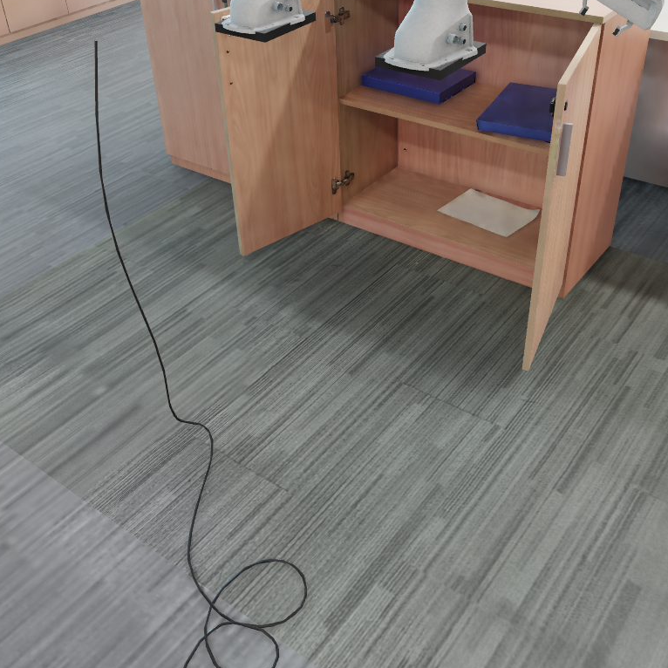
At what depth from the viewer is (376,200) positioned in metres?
2.984

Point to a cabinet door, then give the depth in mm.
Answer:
[571,119], 1928 mm

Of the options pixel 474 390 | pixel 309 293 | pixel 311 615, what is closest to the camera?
pixel 311 615

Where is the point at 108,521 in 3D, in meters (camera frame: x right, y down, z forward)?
(-0.536, 0.446, 1.952)

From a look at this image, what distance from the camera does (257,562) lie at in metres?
1.838

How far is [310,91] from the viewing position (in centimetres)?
261.3

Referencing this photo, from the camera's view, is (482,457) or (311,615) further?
(482,457)

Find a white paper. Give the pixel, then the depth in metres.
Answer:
(505, 214), 2.857 metres

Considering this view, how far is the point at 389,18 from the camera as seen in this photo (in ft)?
9.154

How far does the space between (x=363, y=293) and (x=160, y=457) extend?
886mm

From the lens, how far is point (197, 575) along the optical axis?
182.6 cm

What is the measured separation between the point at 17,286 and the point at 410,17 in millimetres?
1688

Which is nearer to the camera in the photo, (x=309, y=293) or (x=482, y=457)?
(x=482, y=457)

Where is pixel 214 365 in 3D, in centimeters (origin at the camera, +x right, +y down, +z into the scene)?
(-35.2, 9.3, 238.9)

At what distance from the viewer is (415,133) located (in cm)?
305.7

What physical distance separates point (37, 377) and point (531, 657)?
1545 millimetres

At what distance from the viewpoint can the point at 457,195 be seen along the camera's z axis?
298.5 centimetres

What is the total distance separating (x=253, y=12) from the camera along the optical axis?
1.974 m

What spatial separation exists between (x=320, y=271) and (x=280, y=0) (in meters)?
0.984
